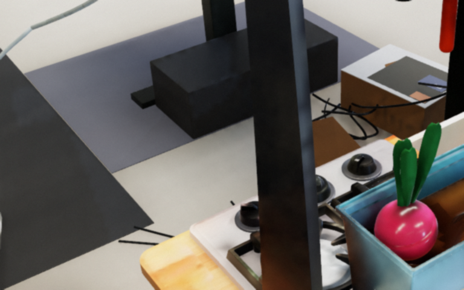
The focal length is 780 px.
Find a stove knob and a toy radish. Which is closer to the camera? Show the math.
Stove knob: pixel (362, 167), depth ≈ 95.5 cm
Toy radish: pixel (407, 222), depth ≈ 65.3 cm
Depths: 65.3 < 95.5
Closer: toy radish
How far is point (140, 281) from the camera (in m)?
1.66
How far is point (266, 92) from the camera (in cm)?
56.9
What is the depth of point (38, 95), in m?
2.34
